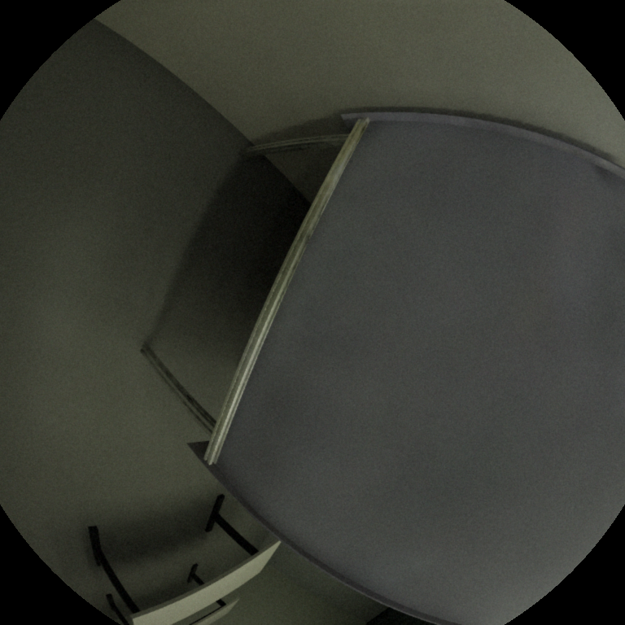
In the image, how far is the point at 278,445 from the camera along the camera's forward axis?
20.40 inches

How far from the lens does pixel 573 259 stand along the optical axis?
0.321 m

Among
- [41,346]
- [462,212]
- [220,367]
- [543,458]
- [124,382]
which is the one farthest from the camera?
[220,367]

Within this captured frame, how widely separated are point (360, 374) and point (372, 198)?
1.418 ft

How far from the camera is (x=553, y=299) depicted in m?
0.337

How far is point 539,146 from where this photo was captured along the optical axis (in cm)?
38.5

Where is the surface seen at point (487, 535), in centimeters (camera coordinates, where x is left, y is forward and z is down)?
(-33.2, 26.1, 42.3)

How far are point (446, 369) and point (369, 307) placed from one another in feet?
0.664

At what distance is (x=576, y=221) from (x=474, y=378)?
0.455 m

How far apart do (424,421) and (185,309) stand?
3.865 feet

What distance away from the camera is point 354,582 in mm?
330

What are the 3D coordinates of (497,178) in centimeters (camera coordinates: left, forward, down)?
(-45.3, 44.0, -32.7)

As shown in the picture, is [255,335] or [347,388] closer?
[347,388]

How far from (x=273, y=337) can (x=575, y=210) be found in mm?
831

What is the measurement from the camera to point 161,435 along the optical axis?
1.229 meters

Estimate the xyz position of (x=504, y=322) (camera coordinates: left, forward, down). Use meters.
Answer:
(-0.363, 0.383, 0.019)

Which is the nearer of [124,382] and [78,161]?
[78,161]

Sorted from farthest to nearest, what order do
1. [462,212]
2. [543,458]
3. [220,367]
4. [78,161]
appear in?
[220,367] → [78,161] → [462,212] → [543,458]

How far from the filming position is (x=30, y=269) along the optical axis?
501 mm

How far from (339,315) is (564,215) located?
1.983 ft

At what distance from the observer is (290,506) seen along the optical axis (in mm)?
458

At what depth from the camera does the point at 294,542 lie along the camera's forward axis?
1.393 feet

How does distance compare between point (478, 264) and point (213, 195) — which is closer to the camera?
point (478, 264)
